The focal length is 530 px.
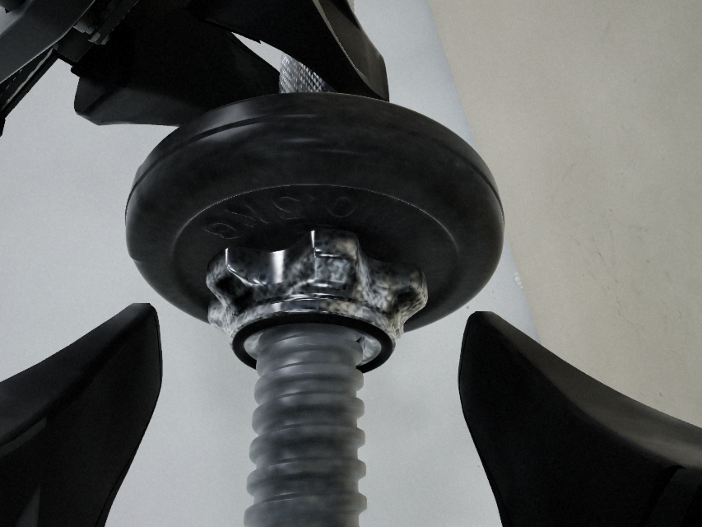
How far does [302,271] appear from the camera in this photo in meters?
0.11

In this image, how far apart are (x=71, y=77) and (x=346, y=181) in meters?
0.50

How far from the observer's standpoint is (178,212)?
10.8cm

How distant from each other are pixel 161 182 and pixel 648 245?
382mm

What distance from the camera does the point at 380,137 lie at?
0.10 m

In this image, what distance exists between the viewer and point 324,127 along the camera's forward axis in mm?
96

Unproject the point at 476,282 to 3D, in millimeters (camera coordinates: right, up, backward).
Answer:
(32, -5, -136)

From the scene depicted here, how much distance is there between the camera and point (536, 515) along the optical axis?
0.291 ft

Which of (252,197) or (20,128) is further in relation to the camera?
(20,128)

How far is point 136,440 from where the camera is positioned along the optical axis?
0.11 metres

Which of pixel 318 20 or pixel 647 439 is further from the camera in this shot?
pixel 318 20

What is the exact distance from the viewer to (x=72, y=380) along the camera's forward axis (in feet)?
0.27

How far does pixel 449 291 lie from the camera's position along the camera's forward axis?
141mm

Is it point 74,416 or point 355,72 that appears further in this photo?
point 355,72

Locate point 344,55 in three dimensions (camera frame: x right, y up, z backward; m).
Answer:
(-0.002, 0.055, -0.138)

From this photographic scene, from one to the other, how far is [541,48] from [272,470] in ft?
1.38

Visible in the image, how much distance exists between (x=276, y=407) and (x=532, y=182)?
1.464 feet

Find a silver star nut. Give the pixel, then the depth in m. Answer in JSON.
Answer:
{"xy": [371, 307], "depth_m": 0.113}
